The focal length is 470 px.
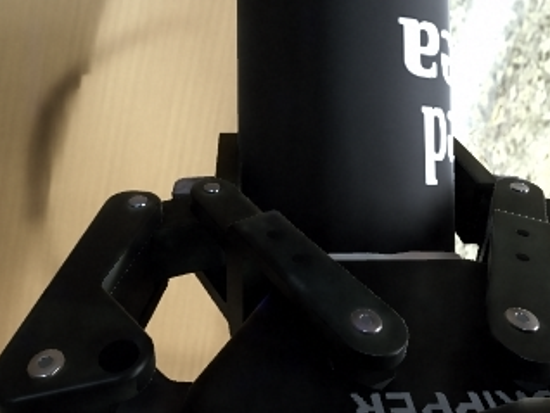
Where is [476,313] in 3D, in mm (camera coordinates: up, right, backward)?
(-19, 37, -92)

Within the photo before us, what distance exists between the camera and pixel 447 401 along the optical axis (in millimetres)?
76

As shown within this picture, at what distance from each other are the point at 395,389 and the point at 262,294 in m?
0.039

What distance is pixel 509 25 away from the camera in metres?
0.313

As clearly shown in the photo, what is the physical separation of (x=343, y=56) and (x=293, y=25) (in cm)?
1.7

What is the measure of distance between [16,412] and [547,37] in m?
0.372

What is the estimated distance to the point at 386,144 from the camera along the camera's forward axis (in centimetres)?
12.1

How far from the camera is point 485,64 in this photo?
316 millimetres

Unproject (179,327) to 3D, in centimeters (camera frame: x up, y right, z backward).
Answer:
(-7.4, -6.1, -30.7)

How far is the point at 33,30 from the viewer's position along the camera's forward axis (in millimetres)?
235

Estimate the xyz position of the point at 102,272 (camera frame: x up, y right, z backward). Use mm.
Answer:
(-12, -34, -94)

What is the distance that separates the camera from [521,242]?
0.326 ft

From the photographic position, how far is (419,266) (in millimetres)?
102

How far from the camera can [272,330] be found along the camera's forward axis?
86 mm

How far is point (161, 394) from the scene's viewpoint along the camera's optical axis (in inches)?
3.22
